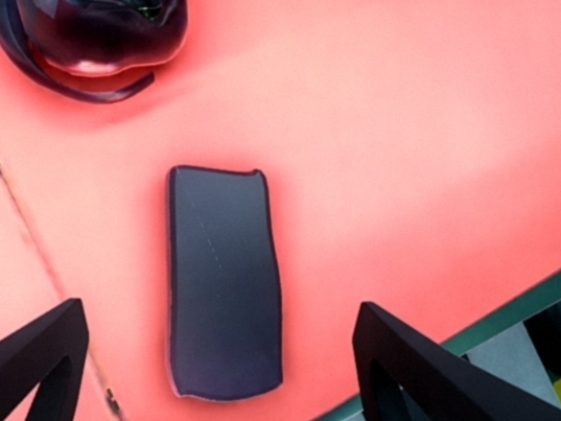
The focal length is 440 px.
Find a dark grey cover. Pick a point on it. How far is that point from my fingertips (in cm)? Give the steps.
Where the fingertips would meet: at (221, 318), depth ≈ 11.6 cm
Dark grey cover: at (216, 258), depth ≈ 16.2 cm
Forward = object depth - fingertip depth = 16.2 - 11.6 = 4.6 cm
Right of the fingertips ≈ -0.3 cm
Down from the fingertips ≈ -1.7 cm
Straight-line distance = √(forward² + right² + down²) = √(4.6² + (-0.3)² + (-1.7)²) = 4.9 cm
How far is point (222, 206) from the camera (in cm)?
16.3
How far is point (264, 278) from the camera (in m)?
0.164
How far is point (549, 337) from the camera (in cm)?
85.0
